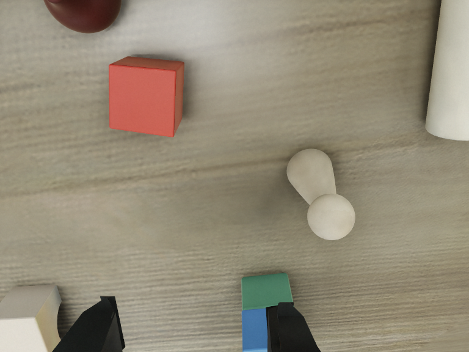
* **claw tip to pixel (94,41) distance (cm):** 13.8
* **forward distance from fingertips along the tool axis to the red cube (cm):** 6.1
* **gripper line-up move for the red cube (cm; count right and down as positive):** (-2.4, -6.8)
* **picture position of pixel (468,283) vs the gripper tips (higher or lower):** higher
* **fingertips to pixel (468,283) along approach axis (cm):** 9.0
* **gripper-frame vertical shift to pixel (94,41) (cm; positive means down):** -8.7
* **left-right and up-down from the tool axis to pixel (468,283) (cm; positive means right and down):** (16.6, 6.1)
